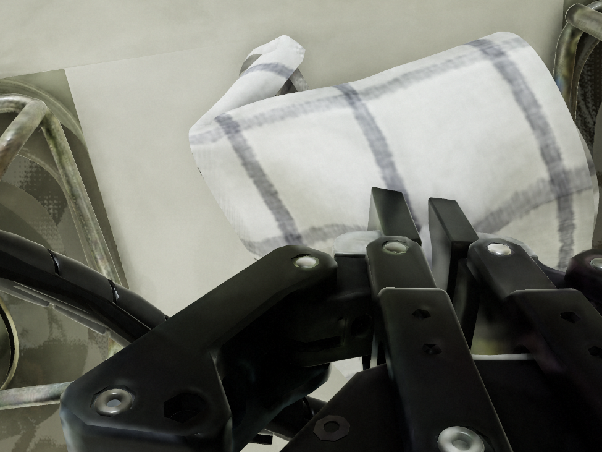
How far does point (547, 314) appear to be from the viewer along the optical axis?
10.0 centimetres

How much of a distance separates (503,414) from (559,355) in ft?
0.038

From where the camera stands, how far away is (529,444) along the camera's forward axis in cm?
8.5

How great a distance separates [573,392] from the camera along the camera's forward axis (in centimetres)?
8.7

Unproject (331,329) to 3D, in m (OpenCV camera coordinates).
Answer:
(0.006, 0.020, 0.124)

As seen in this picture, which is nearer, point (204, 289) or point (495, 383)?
point (495, 383)

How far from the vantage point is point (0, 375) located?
291 millimetres

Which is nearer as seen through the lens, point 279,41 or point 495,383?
point 495,383

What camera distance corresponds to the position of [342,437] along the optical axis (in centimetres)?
8.7

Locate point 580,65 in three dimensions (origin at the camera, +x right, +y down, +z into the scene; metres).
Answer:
(0.103, -0.059, 0.236)

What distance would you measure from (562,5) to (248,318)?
18.4 centimetres

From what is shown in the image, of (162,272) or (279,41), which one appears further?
(162,272)

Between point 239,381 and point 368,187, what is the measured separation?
7.2cm

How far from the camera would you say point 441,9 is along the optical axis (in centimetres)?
22.5

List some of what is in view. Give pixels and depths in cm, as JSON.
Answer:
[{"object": "grate", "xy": [74, 185], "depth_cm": 23.7}]

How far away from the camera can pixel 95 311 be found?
0.421 ft

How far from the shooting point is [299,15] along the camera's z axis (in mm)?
224

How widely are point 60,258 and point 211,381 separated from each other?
5.4cm
